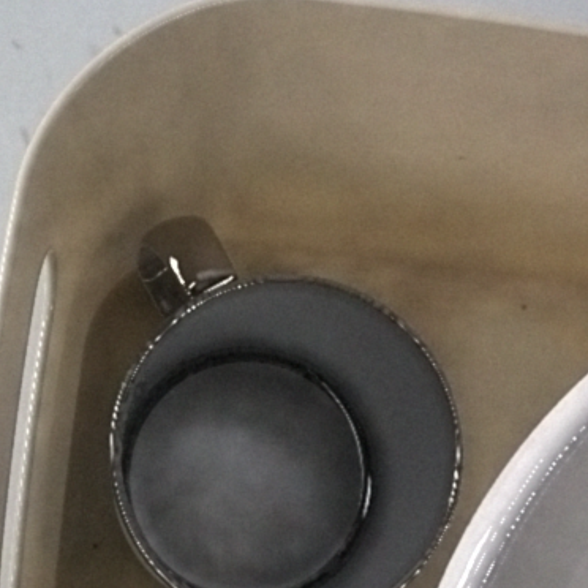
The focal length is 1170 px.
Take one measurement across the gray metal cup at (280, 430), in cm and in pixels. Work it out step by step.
Real size: about 8.3 cm
Edge pixels: (113, 405), (464, 459)
Apparent size = sqrt((464 - 113)^2 + (459 - 405)^2) = 355 px
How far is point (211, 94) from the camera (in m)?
0.25
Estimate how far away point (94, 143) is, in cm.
23.5
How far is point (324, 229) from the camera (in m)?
0.34
